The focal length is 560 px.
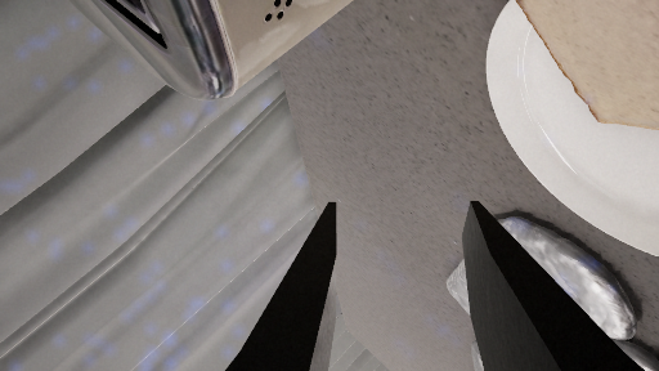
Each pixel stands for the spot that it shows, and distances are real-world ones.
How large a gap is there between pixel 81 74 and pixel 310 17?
31.7cm

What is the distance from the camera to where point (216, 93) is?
217mm

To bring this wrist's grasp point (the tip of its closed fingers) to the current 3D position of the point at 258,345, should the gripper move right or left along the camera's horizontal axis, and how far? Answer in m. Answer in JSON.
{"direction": "left", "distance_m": 0.023}

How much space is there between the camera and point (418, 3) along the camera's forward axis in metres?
0.38

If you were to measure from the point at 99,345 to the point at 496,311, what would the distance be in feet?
2.35

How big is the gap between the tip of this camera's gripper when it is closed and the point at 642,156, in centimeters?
26.3

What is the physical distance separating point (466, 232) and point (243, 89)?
529 mm

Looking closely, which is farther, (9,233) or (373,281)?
(373,281)

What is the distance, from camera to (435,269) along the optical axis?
0.67 meters

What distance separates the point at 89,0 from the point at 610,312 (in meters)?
0.39

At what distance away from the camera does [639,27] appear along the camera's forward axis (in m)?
0.23

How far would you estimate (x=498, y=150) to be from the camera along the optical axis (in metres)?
0.42

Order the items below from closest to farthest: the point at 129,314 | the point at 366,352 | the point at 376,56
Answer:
the point at 376,56 → the point at 129,314 → the point at 366,352

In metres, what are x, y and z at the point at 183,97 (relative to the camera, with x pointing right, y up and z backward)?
(-0.143, 0.086, -0.551)

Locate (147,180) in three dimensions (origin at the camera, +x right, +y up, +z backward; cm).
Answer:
(-19.7, 0.5, -60.9)

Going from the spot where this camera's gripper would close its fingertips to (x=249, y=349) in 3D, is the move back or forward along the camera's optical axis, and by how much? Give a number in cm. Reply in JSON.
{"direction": "back", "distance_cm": 3.4}

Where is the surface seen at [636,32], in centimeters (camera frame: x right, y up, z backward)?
(12.6, 6.3, -23.2)

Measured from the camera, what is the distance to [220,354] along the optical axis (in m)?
1.01

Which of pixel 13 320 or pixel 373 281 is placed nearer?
pixel 13 320

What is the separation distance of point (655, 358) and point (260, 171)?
473mm

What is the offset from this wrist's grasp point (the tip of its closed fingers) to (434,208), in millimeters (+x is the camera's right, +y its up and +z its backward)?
(91, -15, -454)

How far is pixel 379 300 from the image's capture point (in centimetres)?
96.4

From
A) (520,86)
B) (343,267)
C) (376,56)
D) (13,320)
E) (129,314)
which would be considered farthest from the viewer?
(343,267)

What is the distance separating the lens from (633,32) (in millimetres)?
233

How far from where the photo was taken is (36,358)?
2.075ft

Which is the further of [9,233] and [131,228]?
[131,228]

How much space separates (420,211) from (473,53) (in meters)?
0.25
